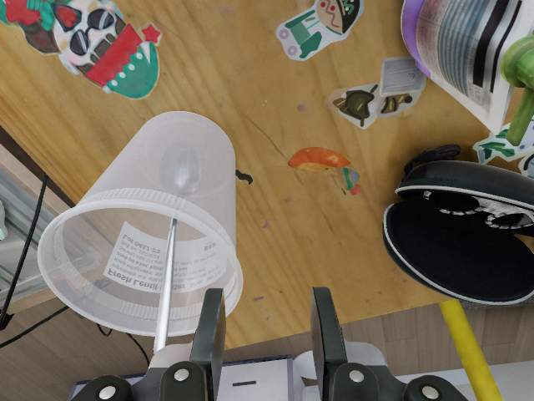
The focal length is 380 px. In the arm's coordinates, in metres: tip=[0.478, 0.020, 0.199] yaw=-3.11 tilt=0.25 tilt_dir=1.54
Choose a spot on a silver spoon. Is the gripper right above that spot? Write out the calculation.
Silver spoon: at (163, 312)
Spot straight below the gripper: (271, 105)
Gap right in the image ≈ -0.072 m
Gap up in the image ≈ -0.092 m
Image right, in the arm's axes = (cos(yaw), sin(yaw)) = (cos(-3.11), sin(-3.11)) = (-1.000, -0.032)
Image up, in the arm's axes = (-sin(yaw), cos(yaw)) = (0.032, -1.000)
Move = gap right × image right + gap up × image up = -0.072 × (-1.000, -0.032) + (-0.092) × (0.032, -1.000) = (0.069, 0.094) m
Target = tip + move = (0.478, 0.020) + (0.069, 0.094) = (0.547, 0.114) m
Length of the move = √(0.069² + 0.094²) = 0.117 m
Lined up (within 0.02 m)? 0.117 ≥ 0.02, so no
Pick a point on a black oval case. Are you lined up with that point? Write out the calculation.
Black oval case: at (446, 256)
Spot straight below the gripper: (271, 105)
Gap right in the image ≈ 0.172 m
Gap up in the image ≈ -0.142 m
Image right, in the arm's axes = (cos(yaw), sin(yaw)) = (cos(-3.11), sin(-3.11)) = (-1.000, -0.032)
Image up, in the arm's axes = (-sin(yaw), cos(yaw)) = (0.032, -1.000)
Move = gap right × image right + gap up × image up = 0.172 × (-1.000, -0.032) + (-0.142) × (0.032, -1.000) = (-0.177, 0.136) m
Target = tip + move = (0.478, 0.020) + (-0.177, 0.136) = (0.301, 0.156) m
Length of the move = √((-0.177)² + 0.136²) = 0.223 m
Lined up (within 0.02 m)? 0.223 ≥ 0.02, so no
